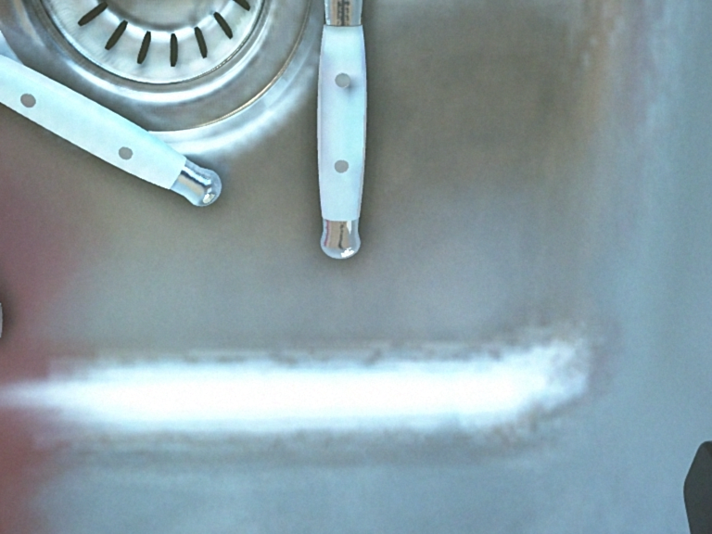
Seen from the camera, the knife seen at (340, 225) lies at a depth of 31.3 cm.
The depth of point (643, 350) is 30.2 cm.
Point (662, 124) has a depth from the camera of 27.5 cm.
